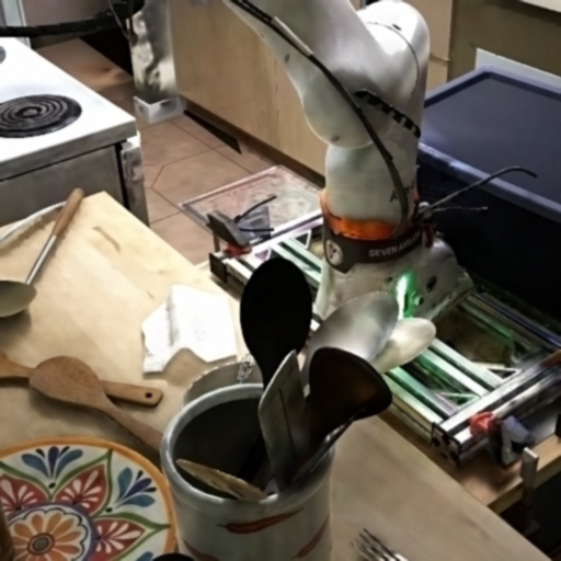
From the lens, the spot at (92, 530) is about 34.4 inches away.
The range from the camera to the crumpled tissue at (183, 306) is 44.8 inches.
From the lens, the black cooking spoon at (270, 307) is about 30.6 inches away.
